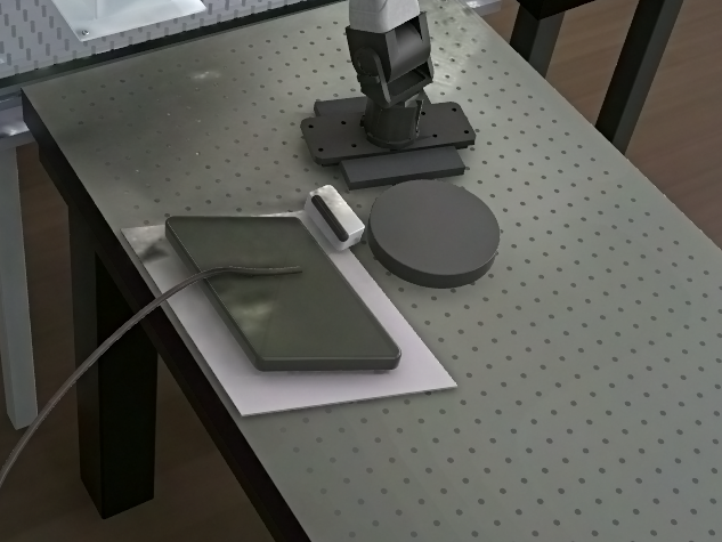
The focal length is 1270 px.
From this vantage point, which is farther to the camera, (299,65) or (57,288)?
(57,288)

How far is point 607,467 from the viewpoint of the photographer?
48.30 inches

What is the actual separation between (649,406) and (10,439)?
116.4cm

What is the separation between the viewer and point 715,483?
4.040 ft

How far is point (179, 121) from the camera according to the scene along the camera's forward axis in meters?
1.48

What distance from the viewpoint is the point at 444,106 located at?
152.4 cm

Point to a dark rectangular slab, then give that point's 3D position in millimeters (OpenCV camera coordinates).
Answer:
[297,314], at (-64, 43, 1265)

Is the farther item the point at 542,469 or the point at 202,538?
the point at 202,538

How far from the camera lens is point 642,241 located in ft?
4.73

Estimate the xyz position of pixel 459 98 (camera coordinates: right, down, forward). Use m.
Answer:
(0.121, -0.213, 1.571)

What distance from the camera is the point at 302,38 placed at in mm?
1613

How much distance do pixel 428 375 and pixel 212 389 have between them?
8.40 inches

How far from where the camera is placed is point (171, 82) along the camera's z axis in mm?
1521

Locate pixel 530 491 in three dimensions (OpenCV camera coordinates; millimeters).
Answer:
(158, 204, 1196)

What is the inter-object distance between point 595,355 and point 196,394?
1.344ft

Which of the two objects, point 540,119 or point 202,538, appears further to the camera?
point 202,538

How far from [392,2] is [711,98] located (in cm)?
174.0

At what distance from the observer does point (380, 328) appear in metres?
1.27
